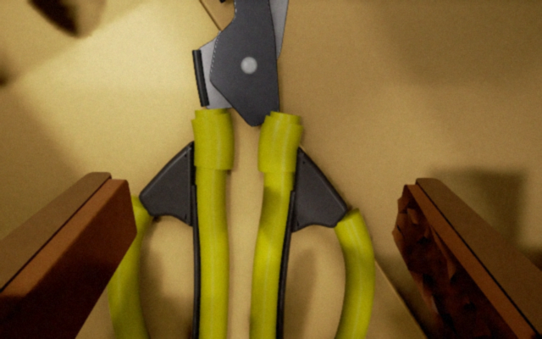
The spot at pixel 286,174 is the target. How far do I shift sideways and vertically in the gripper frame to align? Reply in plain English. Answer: The sideways and vertical offset from the gripper's axis to the spot at pixel 286,174 is 6 mm right and 17 mm down.
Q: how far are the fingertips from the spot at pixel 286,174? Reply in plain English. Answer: About 51 mm.
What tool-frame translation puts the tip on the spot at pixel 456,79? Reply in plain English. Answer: 62 mm right, 12 mm up and 63 mm forward, gripper frame.
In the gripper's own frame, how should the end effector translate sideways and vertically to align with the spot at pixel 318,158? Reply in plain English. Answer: To center the spot at pixel 318,158 on the tool axis, the gripper moves 17 mm right and 14 mm down.
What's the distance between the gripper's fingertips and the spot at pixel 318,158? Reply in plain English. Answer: It measures 59 mm.
